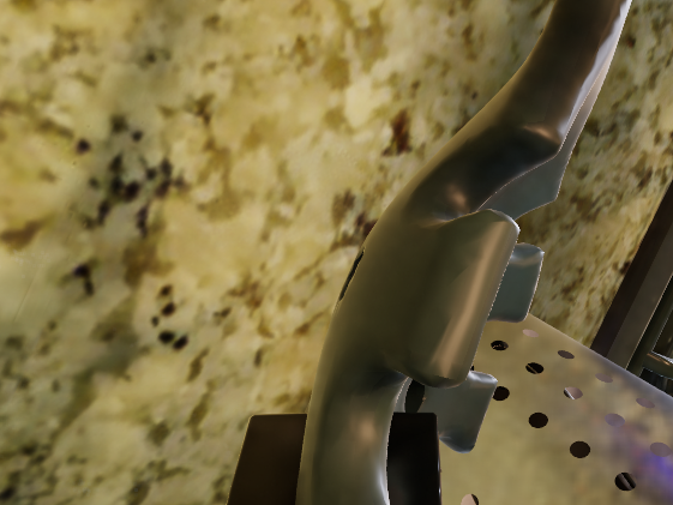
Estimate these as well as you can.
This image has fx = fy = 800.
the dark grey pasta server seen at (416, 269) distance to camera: 7.2 centimetres
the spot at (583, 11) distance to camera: 8.5 centimetres
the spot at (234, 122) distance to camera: 21.9 centimetres
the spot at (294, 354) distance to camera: 26.8 centimetres
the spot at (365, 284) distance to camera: 8.0 centimetres
